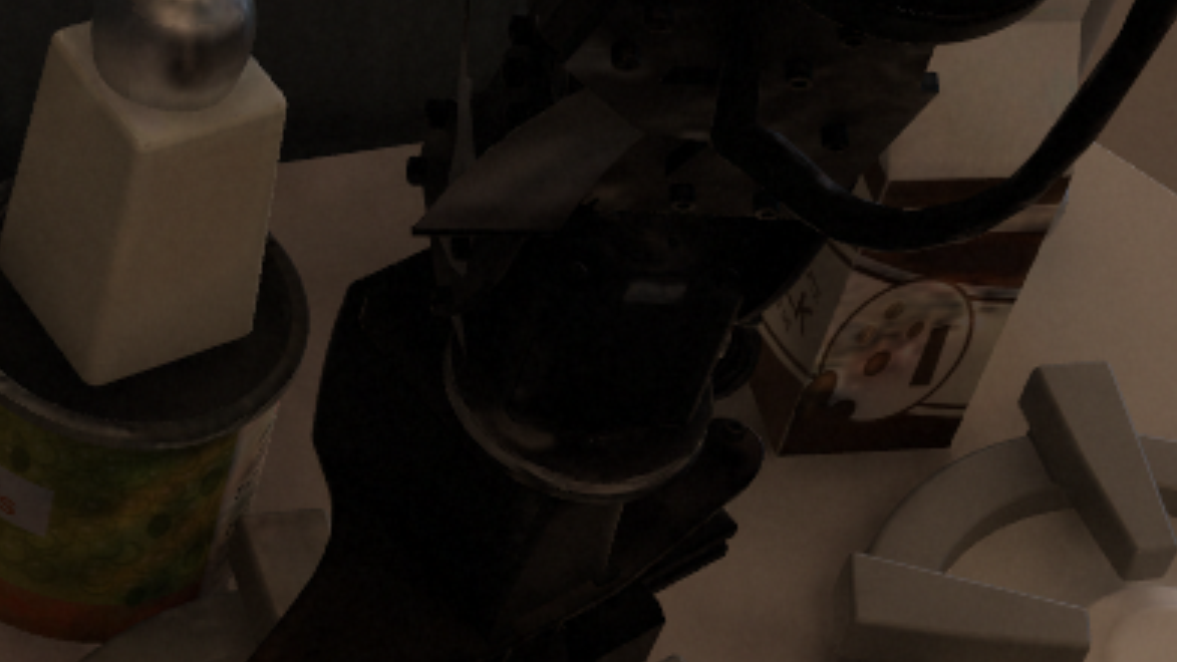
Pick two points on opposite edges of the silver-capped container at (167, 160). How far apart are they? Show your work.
True span ≈ 4.2 cm
Edge pixels: (24, 143), (273, 182)
Span in pixels = √((273 − 24)² + (182 − 143)²) = 252 px
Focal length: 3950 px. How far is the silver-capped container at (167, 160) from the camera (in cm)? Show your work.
Depth = focal length × true span ÷ span in pixels = 3950 × 4.2 ÷ 252 = 65.8 cm
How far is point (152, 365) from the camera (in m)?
0.670
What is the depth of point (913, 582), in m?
0.735
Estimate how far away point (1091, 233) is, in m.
0.843
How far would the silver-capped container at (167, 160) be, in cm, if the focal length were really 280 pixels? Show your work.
Depth = focal length × true span ÷ span in pixels = 280 × 4.2 ÷ 252 = 4.7 cm
